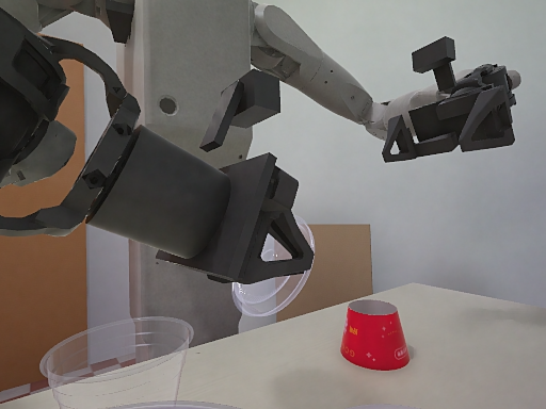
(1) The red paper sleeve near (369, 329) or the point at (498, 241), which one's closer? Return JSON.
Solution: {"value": "red paper sleeve near (369, 329)"}
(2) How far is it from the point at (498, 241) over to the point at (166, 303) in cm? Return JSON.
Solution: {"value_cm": 129.7}
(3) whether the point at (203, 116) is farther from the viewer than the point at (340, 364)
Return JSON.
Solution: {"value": true}
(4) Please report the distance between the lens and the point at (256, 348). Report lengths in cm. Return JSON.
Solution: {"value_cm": 37.5}
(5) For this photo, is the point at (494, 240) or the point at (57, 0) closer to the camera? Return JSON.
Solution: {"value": "point at (57, 0)"}
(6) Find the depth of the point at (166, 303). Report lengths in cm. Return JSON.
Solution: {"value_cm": 48.5}
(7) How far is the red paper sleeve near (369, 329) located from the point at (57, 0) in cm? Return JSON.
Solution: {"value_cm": 70.6}
